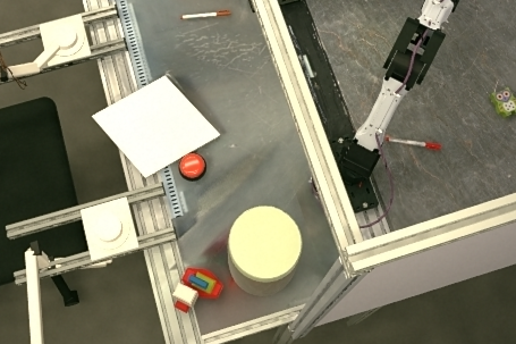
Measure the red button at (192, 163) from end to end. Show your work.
True size ≈ 7.0 cm
Edge pixels: (192, 153), (192, 181)
Apparent size = 181 - 153 = 28 px
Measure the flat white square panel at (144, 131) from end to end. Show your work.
True size ≈ 22.4 cm
Edge pixels: (118, 147), (192, 105)
Apparent size = sqrt((192 - 118)^2 + (147 - 105)^2) = 85 px
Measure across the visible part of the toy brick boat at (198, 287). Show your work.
True size ≈ 11.1 cm
Edge pixels: (184, 312), (209, 271)
Apparent size = sqrt((209 - 184)^2 + (312 - 271)^2) = 48 px
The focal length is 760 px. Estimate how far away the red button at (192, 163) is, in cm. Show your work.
Distance from the camera = focal length * true size / apparent size = 760 * 7.0 / 28 = 190.0 cm
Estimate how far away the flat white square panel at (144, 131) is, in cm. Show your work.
Distance from the camera = focal length * true size / apparent size = 760 * 22.4 / 85 = 200.3 cm
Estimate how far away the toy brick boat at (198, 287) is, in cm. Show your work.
Distance from the camera = focal length * true size / apparent size = 760 * 11.1 / 48 = 175.8 cm
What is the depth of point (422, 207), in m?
1.92
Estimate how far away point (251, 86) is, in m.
2.06
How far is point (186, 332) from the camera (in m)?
1.82
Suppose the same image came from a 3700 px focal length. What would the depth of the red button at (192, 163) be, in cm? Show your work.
Distance from the camera = focal length * true size / apparent size = 3700 * 7.0 / 28 = 925.0 cm
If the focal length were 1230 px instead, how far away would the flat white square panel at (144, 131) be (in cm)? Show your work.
Distance from the camera = focal length * true size / apparent size = 1230 * 22.4 / 85 = 324.1 cm
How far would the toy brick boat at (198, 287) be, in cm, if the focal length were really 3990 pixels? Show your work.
Distance from the camera = focal length * true size / apparent size = 3990 * 11.1 / 48 = 922.7 cm
